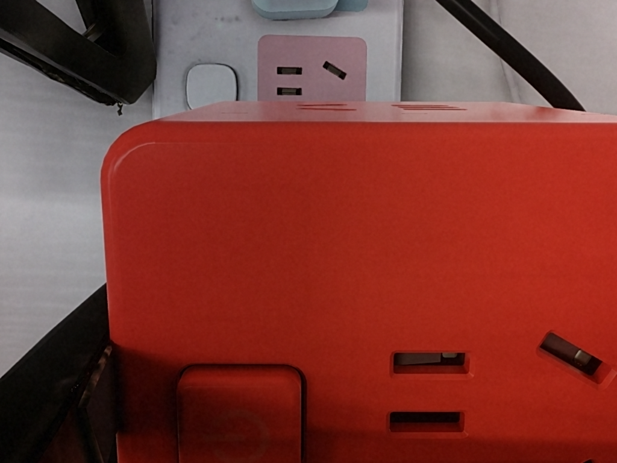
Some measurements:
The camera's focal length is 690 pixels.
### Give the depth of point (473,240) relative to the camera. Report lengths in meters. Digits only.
0.065

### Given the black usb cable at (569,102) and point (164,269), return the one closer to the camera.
point (164,269)

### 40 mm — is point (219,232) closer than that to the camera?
No

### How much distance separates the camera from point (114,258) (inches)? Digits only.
2.6

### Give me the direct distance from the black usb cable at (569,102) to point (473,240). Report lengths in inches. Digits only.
2.3

